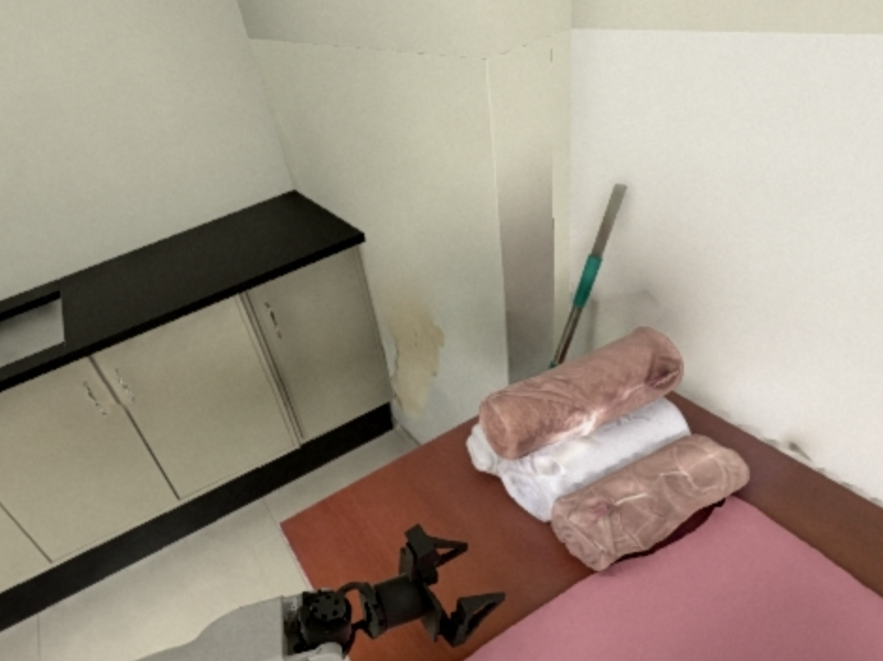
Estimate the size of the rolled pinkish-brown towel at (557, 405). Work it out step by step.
True size ≈ 34.0 cm
Edge pixels: (486, 437), (680, 351)
Size in pixels = √((680 − 486)² + (437 − 351)²) = 212 px
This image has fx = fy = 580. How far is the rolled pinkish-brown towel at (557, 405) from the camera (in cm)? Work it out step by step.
Distance = focal length × true size ÷ size in pixels = 580 × 34.0 ÷ 212 = 93.0 cm
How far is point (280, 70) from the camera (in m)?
1.790
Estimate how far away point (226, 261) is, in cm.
183.1
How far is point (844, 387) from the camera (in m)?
0.844
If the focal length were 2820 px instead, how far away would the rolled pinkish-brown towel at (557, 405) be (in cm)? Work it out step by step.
Distance = focal length × true size ÷ size in pixels = 2820 × 34.0 ÷ 212 = 452.3 cm
